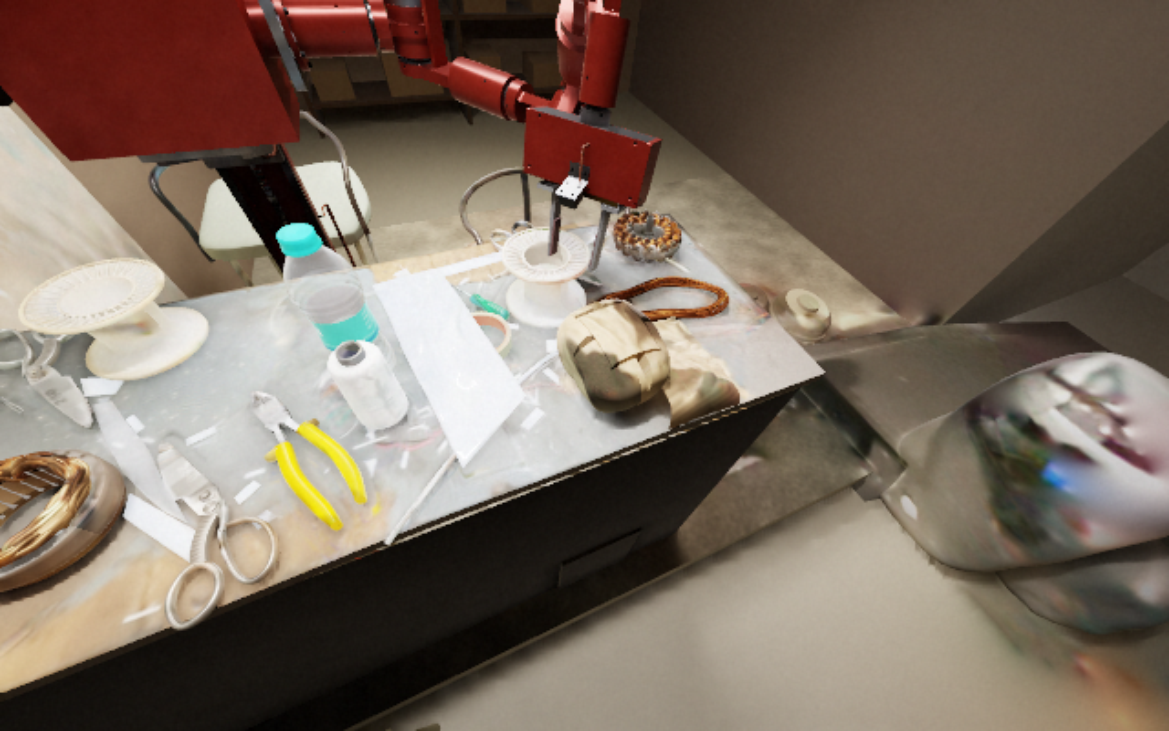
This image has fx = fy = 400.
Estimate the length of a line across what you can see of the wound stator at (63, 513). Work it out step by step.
Actual size ≈ 12.5 cm
Opposite edges: (63, 449), (63, 569)
Size in pixels = 569 - 449 = 120 px
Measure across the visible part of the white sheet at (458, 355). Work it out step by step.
Actual size ≈ 11.2 cm
Opposite edges: (416, 377), (489, 340)
Size in pixels = √((489 - 416)² + (377 - 340)²) = 82 px
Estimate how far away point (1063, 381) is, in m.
1.022
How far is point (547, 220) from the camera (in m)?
2.389
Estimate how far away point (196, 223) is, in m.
1.569
